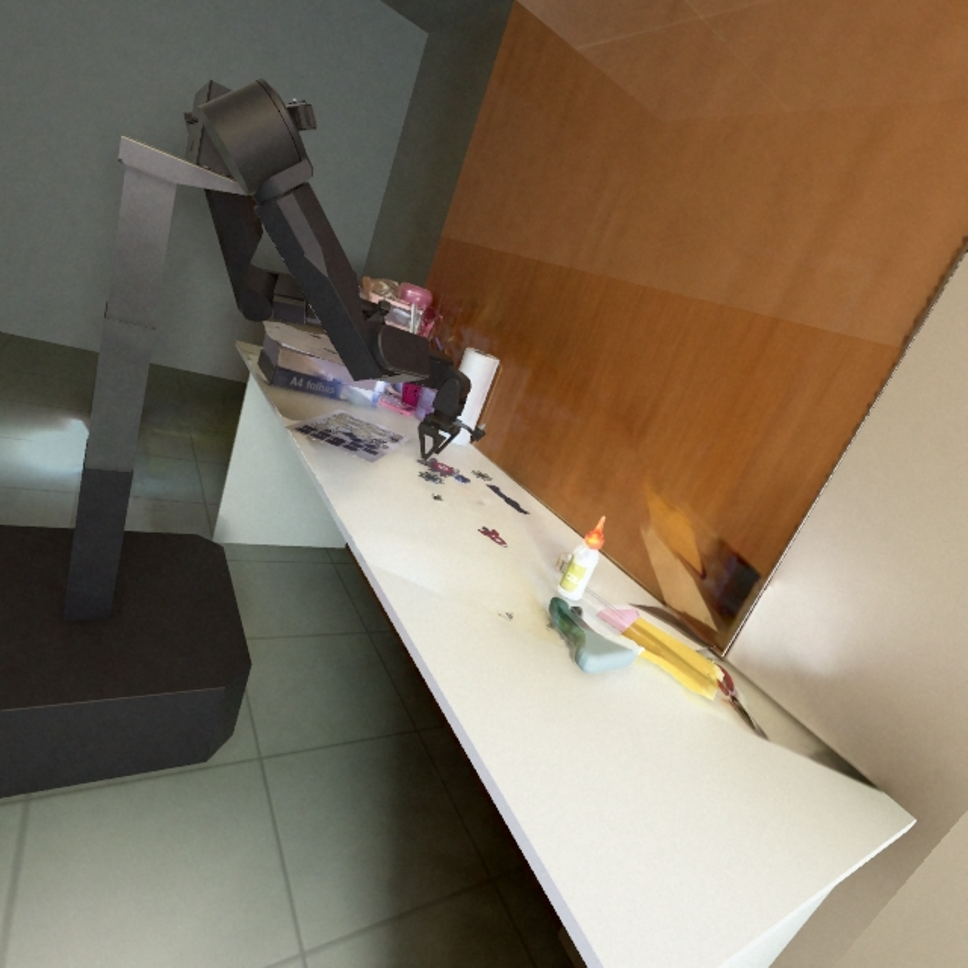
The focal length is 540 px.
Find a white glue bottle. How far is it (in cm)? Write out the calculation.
Position in the image: (581, 560)
Edges: (566, 598), (588, 549)
Size in pixels = sqrt((588 - 566)^2 + (598 - 549)^2) = 54 px
Real size: about 9.4 cm
Depth = focal length * real size / size in pixels = 540 * 9.4 / 54 = 94.0 cm
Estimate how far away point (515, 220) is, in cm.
157.4
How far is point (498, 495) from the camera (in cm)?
127.9
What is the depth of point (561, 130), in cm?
144.6
